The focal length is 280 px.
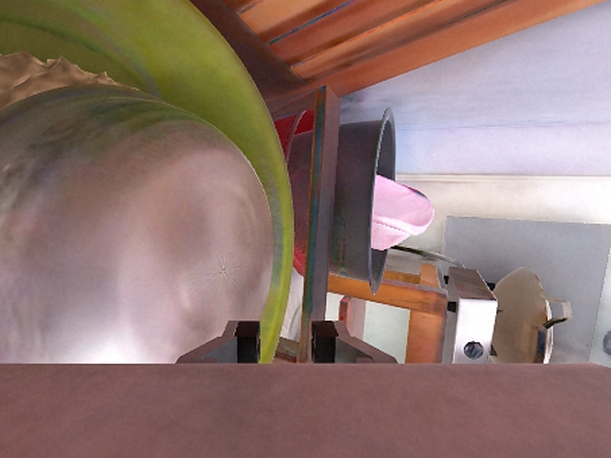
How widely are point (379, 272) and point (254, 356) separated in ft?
1.989

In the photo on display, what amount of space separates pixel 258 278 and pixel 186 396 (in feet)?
0.527

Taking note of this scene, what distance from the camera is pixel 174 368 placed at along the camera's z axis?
0.076 metres

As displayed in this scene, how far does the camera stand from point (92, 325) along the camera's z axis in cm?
10.2

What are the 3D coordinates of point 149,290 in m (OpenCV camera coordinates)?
(-0.072, 0.028, 0.123)

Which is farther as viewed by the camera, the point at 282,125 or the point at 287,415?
the point at 282,125

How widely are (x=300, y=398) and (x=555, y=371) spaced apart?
0.071 metres

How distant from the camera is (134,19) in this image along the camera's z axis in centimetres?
14.0

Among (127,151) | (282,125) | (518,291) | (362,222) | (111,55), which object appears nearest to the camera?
(127,151)

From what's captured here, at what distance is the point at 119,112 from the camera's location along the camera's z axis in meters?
0.129

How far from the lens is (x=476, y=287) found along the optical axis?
0.882 metres

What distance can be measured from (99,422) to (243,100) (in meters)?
0.212

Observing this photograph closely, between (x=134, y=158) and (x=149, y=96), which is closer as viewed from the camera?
(x=134, y=158)

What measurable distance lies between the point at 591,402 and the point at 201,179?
163 mm

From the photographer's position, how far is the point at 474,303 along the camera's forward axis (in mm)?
783

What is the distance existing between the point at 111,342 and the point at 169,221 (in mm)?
57

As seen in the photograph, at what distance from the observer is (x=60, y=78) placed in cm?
13.8

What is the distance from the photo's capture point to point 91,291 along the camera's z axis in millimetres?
101

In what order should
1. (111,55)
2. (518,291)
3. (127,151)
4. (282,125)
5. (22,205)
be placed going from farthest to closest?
(518,291), (282,125), (111,55), (127,151), (22,205)

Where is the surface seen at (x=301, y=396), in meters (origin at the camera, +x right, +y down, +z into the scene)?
(-0.002, 0.040, 0.068)

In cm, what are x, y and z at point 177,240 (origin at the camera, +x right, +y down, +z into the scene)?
(-6.6, 0.6, 13.7)

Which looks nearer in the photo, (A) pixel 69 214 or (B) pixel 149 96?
(A) pixel 69 214

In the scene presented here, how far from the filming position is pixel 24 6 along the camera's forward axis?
11.5 cm
